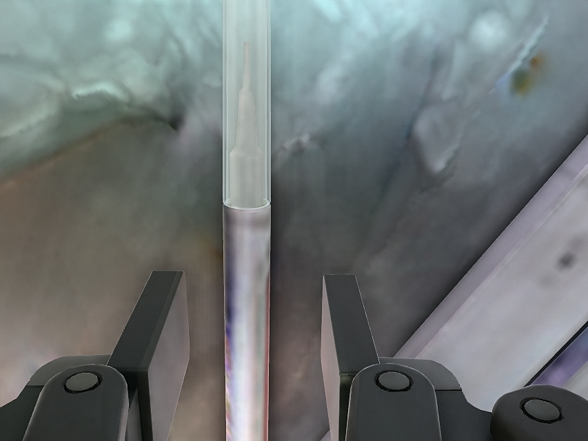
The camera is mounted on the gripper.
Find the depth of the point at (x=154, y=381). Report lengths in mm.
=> 96
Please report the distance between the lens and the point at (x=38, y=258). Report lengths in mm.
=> 143
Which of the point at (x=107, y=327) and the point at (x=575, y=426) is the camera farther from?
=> point at (x=107, y=327)
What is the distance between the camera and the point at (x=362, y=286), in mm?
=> 146
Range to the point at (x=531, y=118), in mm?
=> 133
